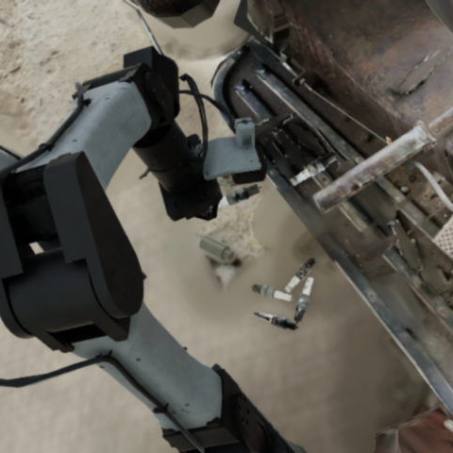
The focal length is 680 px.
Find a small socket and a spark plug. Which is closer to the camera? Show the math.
Small socket: pixel (217, 248), depth ≈ 119.2 cm
Spark plug: pixel (243, 196), depth ≈ 89.5 cm
Compare the depths: 89.5 < 119.2
Answer: spark plug
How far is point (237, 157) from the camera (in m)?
0.817
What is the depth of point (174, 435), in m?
0.677
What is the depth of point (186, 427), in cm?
67.3
